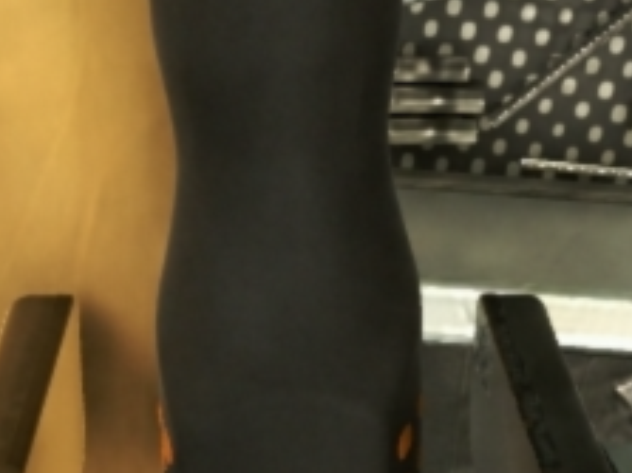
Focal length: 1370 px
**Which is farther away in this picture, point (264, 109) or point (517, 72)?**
Point (517, 72) is more distant.

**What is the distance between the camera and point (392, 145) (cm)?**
Close to 27.7 centimetres.

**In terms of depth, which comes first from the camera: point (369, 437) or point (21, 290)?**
Pretty sure it's point (369, 437).

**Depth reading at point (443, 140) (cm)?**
Looks like 27.0 centimetres.

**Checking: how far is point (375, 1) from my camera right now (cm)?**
The depth is 11.7 centimetres.

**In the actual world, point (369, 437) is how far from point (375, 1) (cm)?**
That's roughly 4.0 centimetres.

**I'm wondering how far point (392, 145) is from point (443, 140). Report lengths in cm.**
About 1.2 centimetres apart.

